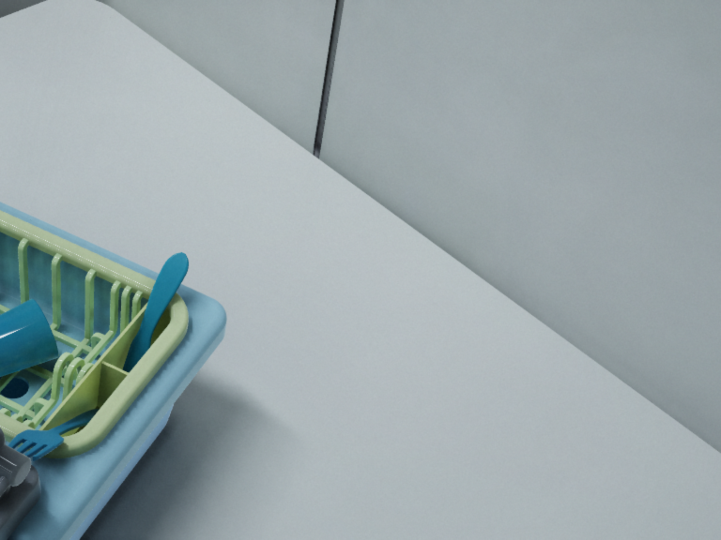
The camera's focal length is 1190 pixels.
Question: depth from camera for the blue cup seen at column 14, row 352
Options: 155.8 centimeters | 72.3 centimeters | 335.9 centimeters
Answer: 72.3 centimeters

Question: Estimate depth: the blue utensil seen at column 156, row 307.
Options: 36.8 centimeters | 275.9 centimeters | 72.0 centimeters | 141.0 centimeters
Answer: 72.0 centimeters

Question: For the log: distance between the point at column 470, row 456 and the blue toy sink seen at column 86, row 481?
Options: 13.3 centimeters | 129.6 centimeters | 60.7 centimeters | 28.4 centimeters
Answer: 28.4 centimeters

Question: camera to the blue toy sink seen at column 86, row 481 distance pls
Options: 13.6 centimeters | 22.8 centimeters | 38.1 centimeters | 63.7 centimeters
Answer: 63.7 centimeters

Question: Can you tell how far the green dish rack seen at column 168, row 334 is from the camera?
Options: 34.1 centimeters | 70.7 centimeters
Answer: 70.7 centimeters

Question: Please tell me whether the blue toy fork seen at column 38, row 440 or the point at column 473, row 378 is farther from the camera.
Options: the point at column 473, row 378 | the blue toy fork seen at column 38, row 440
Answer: the point at column 473, row 378

